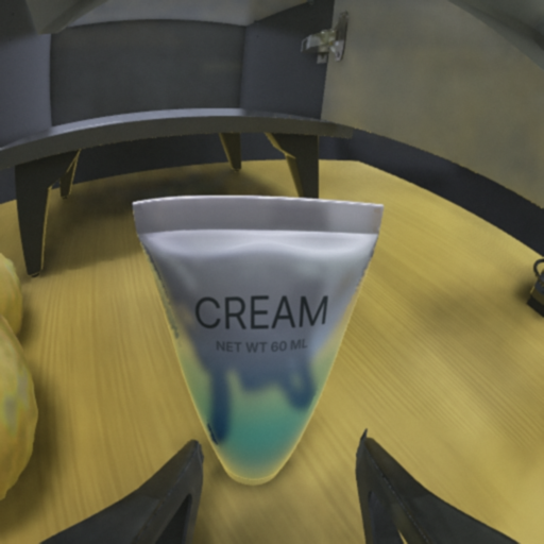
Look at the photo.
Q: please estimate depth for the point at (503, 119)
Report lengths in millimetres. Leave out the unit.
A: 94
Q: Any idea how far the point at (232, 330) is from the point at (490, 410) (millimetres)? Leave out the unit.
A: 200
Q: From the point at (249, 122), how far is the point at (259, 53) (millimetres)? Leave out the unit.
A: 288
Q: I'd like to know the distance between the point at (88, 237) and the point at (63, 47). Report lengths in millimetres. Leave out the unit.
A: 357
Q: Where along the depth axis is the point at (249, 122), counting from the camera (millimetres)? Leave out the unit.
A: 238
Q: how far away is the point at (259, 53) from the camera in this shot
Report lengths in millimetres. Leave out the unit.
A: 389
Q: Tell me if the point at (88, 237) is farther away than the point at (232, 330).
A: yes
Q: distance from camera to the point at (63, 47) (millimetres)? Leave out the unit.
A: 262
